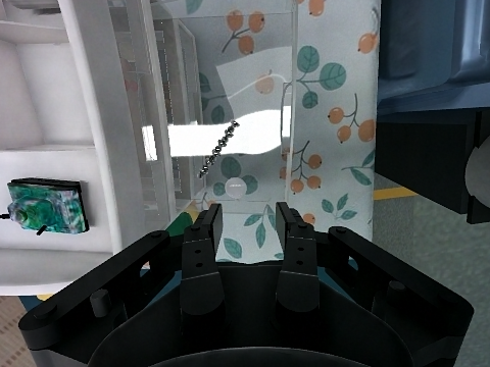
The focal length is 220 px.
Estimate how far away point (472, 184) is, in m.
0.314
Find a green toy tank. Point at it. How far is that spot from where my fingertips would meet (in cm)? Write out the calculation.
Where the fingertips would meet: at (249, 218), depth: about 15.5 cm
Green toy tank: at (65, 215), depth: about 14.2 cm
Forward = object depth - fingertip depth = 14.2 - 15.5 = -1.3 cm
Right of the fingertips: about -12.1 cm
Down from the fingertips: about -0.3 cm
Straight-line distance = sqrt(forward^2 + right^2 + down^2) = sqrt((-1.3)^2 + (-12.1)^2 + (-0.3)^2) = 12.2 cm
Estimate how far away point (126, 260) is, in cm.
8.9
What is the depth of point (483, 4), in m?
0.291
